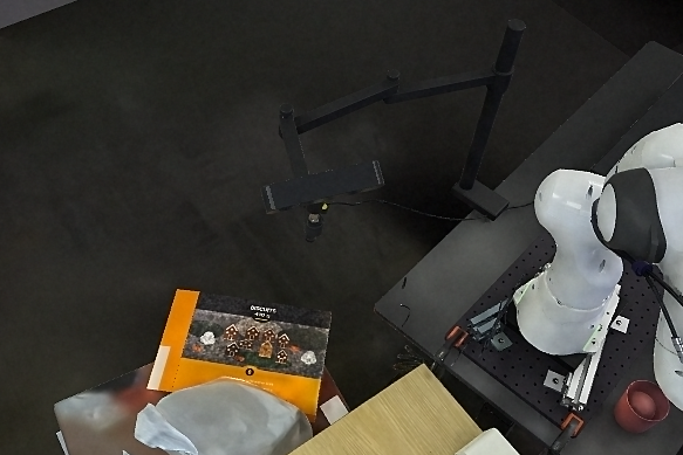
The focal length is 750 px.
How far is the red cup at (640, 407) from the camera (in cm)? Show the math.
Actual span ≈ 7.8 cm
Opposite edges: (627, 388), (652, 425)
Apparent span = √((652 − 627)² + (425 − 388)²) = 45 px
Depth = focal length × actual span ÷ apparent span = 750 × 7.8 ÷ 45 = 130.0 cm
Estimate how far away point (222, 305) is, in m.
1.68
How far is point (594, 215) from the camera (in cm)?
97.4
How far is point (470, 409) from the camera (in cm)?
219.3
